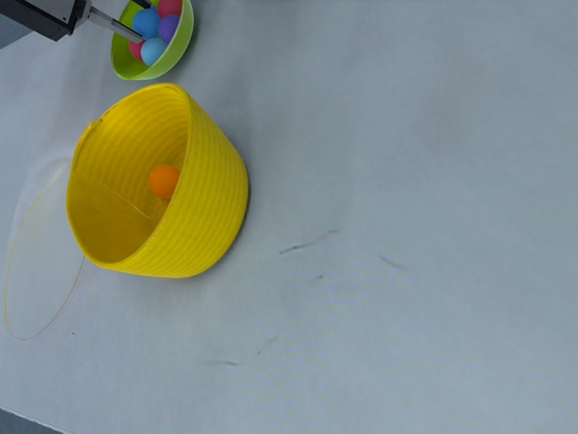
For the yellow basket at (157,130) versus the green bowl at (119,46), closer to the camera is the yellow basket.
For the spot at (33,307) versus the spot at (414,103), closer to the camera is the spot at (414,103).
For the spot at (573,231) versus the spot at (338,18), closer to the camera is the spot at (573,231).
For the spot at (548,10) versus the spot at (312,91), closer to the camera is the spot at (548,10).
The estimated depth of the spot at (208,25) from the camera is 71.8 centimeters.
